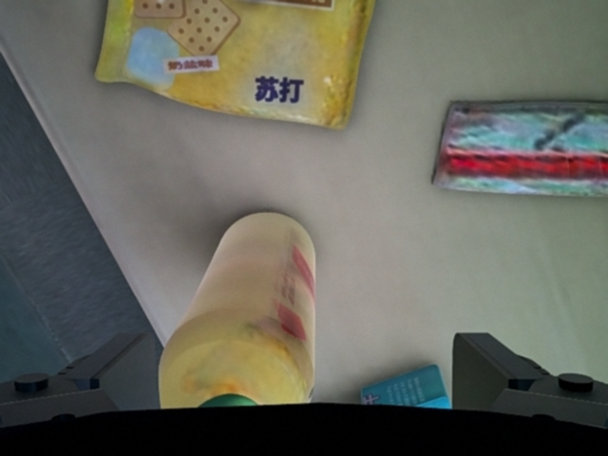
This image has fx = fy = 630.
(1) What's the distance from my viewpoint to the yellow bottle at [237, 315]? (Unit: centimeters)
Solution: 25.2
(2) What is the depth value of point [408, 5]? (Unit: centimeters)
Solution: 37.1
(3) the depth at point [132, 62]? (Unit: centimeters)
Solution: 36.4
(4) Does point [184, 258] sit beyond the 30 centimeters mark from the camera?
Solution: Yes
